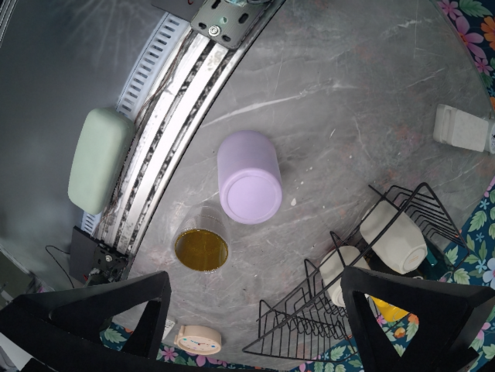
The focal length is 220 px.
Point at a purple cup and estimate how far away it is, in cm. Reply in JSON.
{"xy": [243, 157], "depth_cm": 22.1}
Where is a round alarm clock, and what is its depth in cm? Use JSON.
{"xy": [204, 336], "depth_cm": 47.2}
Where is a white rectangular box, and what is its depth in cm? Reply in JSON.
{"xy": [462, 123], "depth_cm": 25.5}
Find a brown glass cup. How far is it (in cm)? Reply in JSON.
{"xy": [196, 251], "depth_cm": 32.8}
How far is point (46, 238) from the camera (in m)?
0.375
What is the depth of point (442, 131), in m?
0.293
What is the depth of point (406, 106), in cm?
29.8
